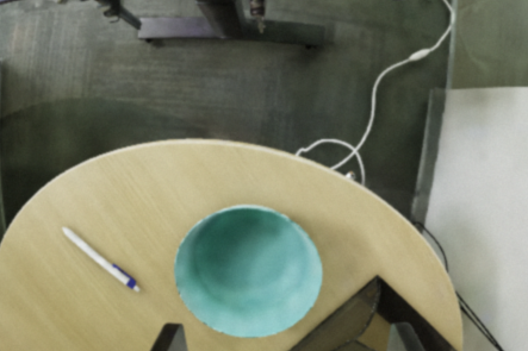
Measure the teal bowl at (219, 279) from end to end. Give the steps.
Physical size ≈ 17.1 cm
Opposite edges: (174, 271), (321, 271)
Apparent size = 321 - 174 = 147 px
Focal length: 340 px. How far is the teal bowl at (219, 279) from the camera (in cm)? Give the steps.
Depth = focal length · physical size / apparent size = 340 · 17.1 / 147 = 39.6 cm
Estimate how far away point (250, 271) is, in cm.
44.2
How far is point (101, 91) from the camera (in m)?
1.055
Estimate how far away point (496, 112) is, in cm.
77.1
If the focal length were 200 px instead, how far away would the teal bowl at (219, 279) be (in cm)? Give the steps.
Depth = focal length · physical size / apparent size = 200 · 17.1 / 147 = 23.3 cm
